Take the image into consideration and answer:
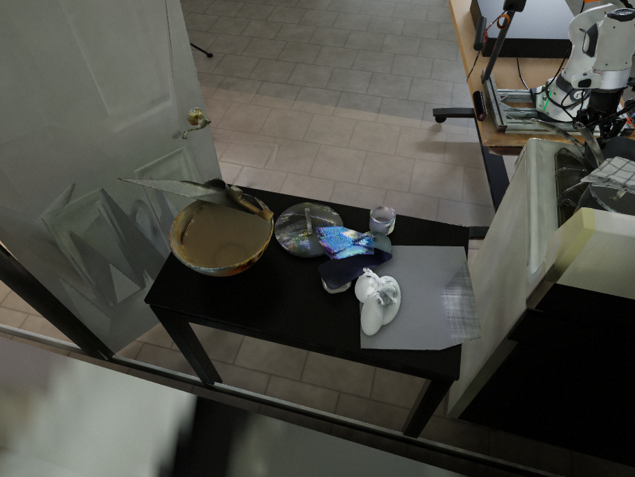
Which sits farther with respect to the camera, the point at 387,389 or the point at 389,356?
the point at 387,389

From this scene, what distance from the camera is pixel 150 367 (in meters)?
1.766

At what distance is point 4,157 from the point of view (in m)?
1.140

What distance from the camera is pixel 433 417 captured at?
1688 millimetres

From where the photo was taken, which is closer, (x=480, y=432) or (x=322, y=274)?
(x=322, y=274)

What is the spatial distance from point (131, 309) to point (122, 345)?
20.1cm

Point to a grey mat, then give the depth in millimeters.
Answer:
(449, 298), 1182 millimeters

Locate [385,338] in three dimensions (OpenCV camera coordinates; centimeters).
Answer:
(18.1, 26.7, 111.5)

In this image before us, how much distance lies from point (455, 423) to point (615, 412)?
0.592 meters

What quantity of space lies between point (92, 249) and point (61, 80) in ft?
1.919

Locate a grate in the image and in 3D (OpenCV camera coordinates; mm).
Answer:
[560,198], at (679, -110, 1164)

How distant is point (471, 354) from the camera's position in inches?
57.66

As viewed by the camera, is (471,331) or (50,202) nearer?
(471,331)

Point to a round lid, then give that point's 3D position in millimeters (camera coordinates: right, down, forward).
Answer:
[298,242], at (-59, 13, 1293)

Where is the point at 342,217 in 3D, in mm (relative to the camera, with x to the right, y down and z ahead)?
(81, -69, 1384)

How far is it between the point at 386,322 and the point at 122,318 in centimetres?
118.5

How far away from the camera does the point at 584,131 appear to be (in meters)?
1.114

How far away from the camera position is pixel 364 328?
112.0cm

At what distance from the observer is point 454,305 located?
1168 millimetres

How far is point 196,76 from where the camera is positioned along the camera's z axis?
1.408m
